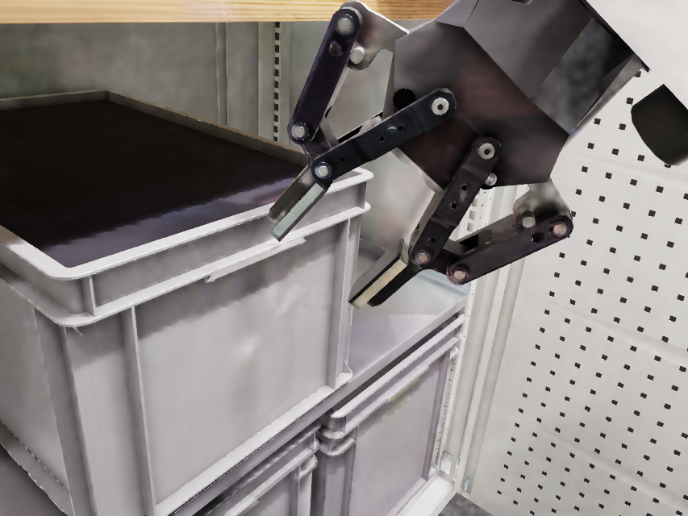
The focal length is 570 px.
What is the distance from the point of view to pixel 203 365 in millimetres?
599

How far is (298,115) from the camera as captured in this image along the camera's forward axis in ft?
0.786

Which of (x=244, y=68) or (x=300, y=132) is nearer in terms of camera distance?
(x=300, y=132)

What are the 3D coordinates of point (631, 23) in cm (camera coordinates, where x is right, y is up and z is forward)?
(6.6, 5.4, 13.0)

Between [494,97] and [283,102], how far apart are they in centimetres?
112.6

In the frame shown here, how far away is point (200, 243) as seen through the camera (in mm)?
532

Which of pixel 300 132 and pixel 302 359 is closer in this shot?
pixel 300 132

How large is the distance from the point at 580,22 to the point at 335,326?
0.605 m

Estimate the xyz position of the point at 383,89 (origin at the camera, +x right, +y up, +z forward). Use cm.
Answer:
(7.9, 33.7, 113.6)

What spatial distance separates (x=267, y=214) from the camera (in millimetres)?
570

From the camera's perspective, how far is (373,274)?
27.5cm

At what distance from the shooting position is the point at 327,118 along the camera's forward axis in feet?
4.107

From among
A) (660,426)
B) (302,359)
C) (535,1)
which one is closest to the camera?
(535,1)

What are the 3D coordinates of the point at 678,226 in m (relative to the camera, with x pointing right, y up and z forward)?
(0.496, 0.047, 0.826)

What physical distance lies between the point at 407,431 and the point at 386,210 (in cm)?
45.7

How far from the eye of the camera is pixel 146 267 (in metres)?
0.494

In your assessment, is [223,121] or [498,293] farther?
[223,121]

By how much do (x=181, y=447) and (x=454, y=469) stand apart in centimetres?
86.7

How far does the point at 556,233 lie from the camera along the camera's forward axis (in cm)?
24.0

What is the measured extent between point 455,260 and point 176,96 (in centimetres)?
103.9

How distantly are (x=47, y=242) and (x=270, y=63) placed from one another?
0.869 m

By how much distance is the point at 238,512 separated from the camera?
2.434 ft

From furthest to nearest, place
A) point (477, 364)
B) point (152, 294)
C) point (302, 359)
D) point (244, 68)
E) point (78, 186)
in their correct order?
1. point (244, 68)
2. point (477, 364)
3. point (302, 359)
4. point (78, 186)
5. point (152, 294)
